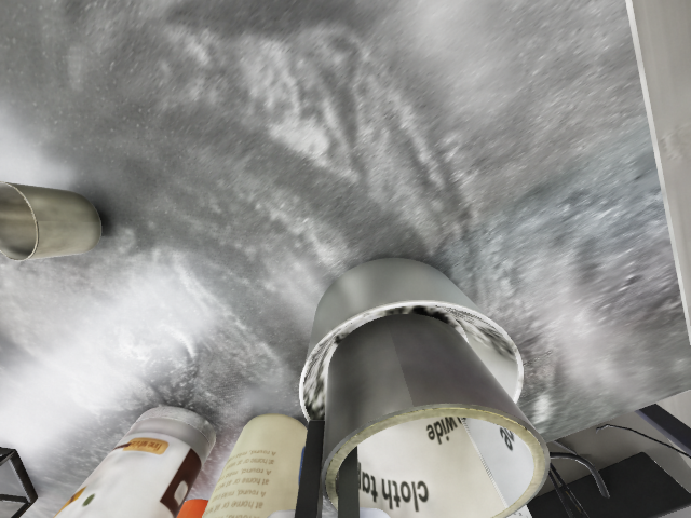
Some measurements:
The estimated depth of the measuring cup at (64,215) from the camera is 11.6 cm.
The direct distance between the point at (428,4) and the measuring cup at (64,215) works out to 22.3 cm.
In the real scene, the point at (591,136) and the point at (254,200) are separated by 20.9 cm, point to point.
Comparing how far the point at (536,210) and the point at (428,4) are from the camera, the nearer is the point at (428,4).
